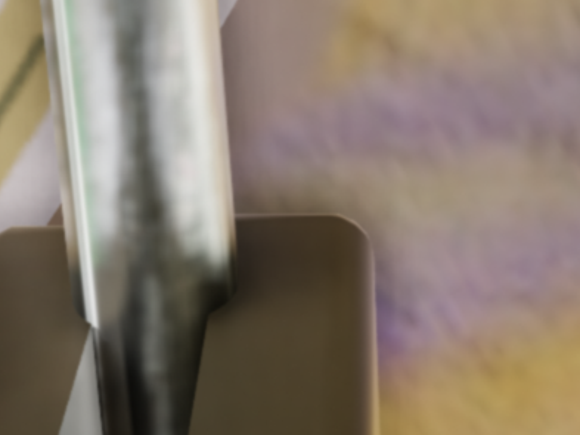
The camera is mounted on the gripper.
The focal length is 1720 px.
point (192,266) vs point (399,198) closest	point (192,266)
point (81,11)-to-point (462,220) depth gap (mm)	28
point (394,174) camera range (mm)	88
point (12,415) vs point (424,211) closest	point (12,415)
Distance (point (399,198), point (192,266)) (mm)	25
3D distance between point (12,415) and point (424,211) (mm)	33
